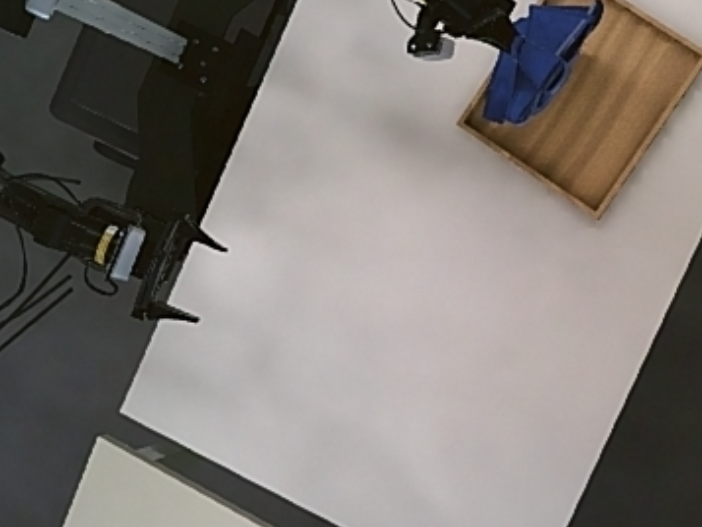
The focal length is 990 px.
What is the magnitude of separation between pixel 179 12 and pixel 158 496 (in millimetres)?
784

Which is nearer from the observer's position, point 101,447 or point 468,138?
point 468,138

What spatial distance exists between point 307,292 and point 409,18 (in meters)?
0.46

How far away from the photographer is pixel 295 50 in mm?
1607

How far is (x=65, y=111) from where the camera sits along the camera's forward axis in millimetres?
2296

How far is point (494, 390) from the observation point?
4.890ft

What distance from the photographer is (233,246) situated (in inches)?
64.31

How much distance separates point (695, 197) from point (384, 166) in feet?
1.57

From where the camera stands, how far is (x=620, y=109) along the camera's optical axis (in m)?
1.43

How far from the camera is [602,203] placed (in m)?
1.42

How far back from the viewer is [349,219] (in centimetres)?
157.2

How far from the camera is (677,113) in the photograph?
1411 mm

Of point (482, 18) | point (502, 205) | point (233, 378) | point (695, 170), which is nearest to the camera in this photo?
point (482, 18)

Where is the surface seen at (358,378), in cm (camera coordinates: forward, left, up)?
(156.1, -1.3, -18.0)

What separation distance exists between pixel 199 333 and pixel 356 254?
29.2 cm

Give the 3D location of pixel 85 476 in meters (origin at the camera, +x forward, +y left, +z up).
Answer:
(1.708, 0.431, -0.351)
